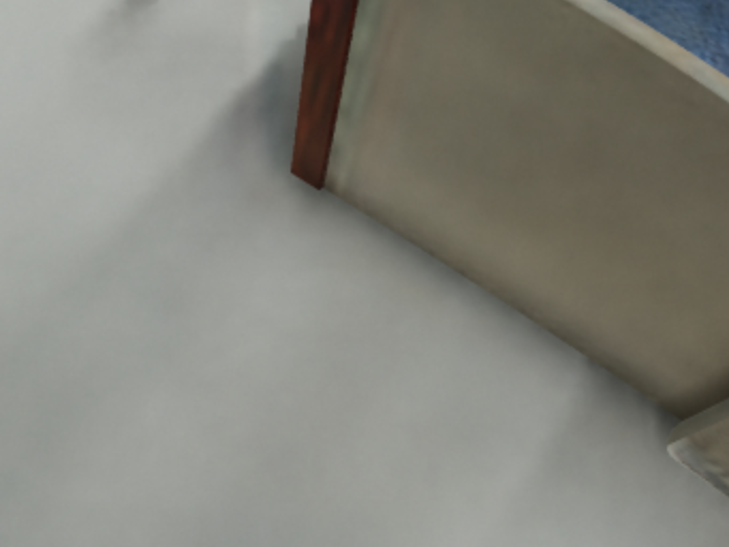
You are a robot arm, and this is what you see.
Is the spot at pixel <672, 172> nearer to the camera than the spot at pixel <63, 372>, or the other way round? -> The spot at pixel <672, 172>.
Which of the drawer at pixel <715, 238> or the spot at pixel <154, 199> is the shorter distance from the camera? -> The drawer at pixel <715, 238>.
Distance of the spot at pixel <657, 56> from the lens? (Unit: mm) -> About 113 millimetres.
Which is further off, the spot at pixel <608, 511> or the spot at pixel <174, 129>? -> The spot at pixel <174, 129>.
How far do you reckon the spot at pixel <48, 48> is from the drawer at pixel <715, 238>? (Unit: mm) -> About 175 millimetres.
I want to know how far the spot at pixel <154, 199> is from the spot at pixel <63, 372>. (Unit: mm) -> About 48 millimetres.
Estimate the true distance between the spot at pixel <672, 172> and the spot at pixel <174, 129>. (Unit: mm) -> About 124 millimetres.
